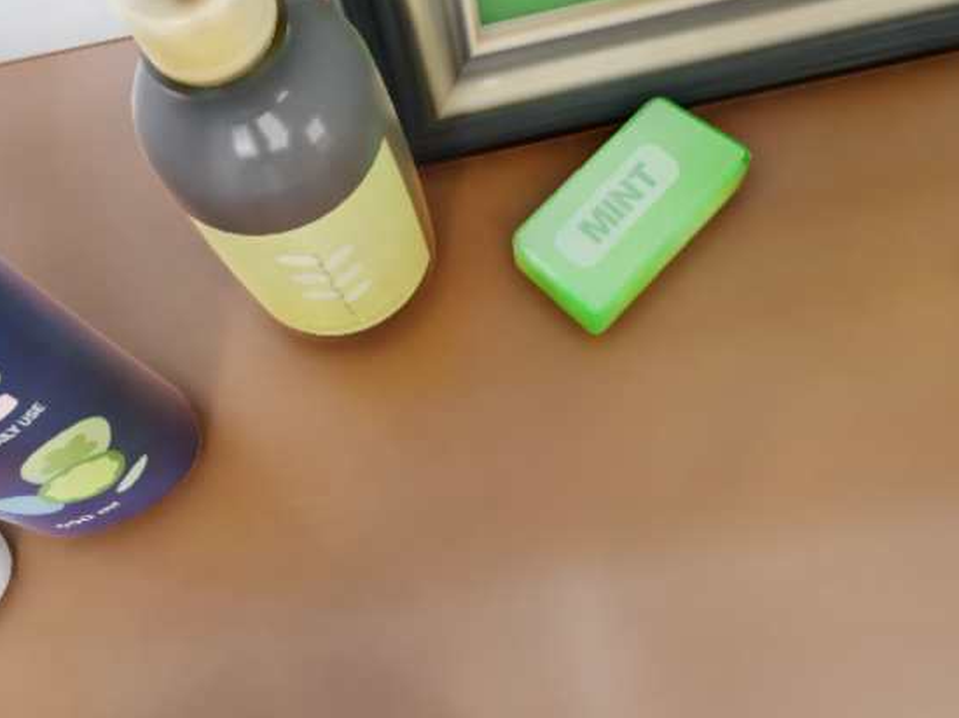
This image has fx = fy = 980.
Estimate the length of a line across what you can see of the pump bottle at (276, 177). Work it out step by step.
True span ≈ 7.1 cm
Endpoints: (192, 225), (394, 111)
Span in the image = √((394 - 192)² + (225 - 111)²) = 232 px
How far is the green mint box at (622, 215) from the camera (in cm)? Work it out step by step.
True span ≈ 8.7 cm
Endpoints: (547, 295), (708, 124)
Span in the image = √((708 - 547)² + (295 - 124)²) = 235 px
Distance from the camera = focal length · true span / span in the image = 980 · 8.7 / 235 = 36.3 cm
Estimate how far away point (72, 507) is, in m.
0.35
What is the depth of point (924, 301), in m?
0.38
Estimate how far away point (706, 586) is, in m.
0.36
